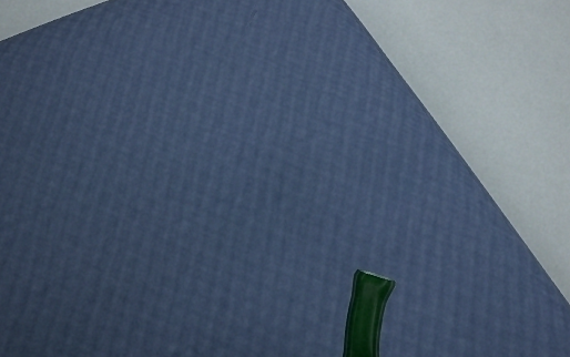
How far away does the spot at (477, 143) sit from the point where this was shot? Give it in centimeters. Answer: about 31.5 centimeters
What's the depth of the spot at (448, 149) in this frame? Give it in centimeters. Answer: about 27.2 centimeters
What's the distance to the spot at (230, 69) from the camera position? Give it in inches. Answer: about 11.0 inches
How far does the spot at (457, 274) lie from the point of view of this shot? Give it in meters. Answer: about 0.244 meters
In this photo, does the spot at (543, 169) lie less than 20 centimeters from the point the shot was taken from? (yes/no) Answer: no
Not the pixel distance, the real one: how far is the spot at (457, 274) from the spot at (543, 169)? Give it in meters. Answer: about 0.090 meters
